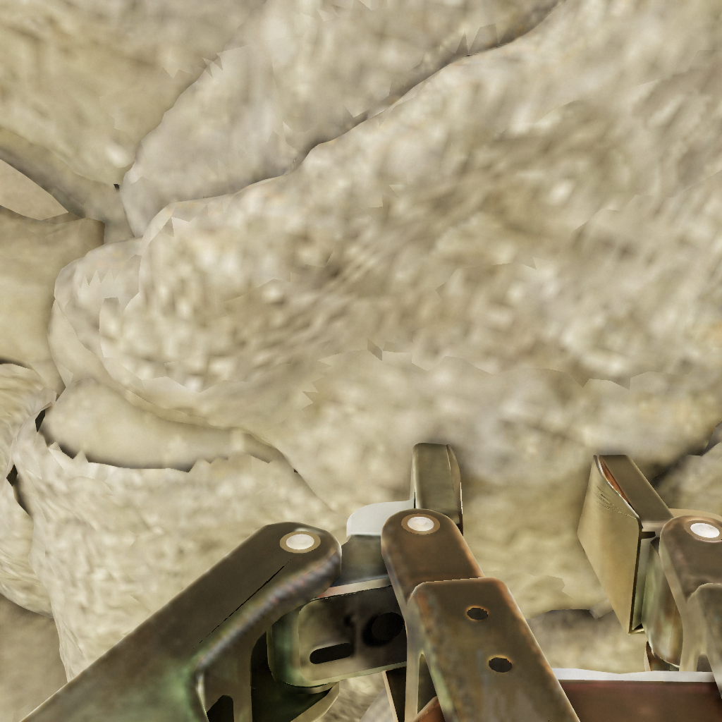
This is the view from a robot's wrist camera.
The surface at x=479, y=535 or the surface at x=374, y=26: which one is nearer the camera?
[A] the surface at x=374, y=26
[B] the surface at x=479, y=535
A
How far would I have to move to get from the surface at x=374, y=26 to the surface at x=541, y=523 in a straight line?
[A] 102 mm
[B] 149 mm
A
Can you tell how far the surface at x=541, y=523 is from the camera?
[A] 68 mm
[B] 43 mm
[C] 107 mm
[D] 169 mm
D
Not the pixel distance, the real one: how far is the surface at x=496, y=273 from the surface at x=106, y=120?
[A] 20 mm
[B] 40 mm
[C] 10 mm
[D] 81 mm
D
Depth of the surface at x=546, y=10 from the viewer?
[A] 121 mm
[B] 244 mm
A
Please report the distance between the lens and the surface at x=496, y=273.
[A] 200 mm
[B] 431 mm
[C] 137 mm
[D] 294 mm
C
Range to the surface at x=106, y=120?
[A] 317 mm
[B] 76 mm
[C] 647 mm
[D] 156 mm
D
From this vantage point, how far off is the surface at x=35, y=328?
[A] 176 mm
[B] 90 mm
A
